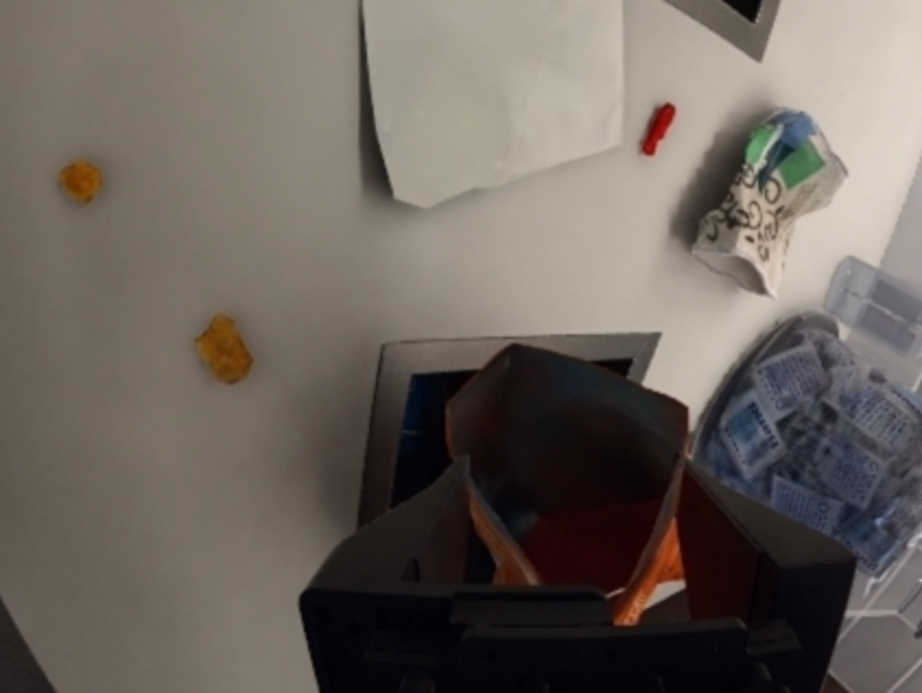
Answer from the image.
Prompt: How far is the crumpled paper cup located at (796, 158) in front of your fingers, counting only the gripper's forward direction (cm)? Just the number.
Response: 12.3

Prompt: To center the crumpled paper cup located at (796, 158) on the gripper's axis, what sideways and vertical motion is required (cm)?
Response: right by 13.4, then up by 13.2

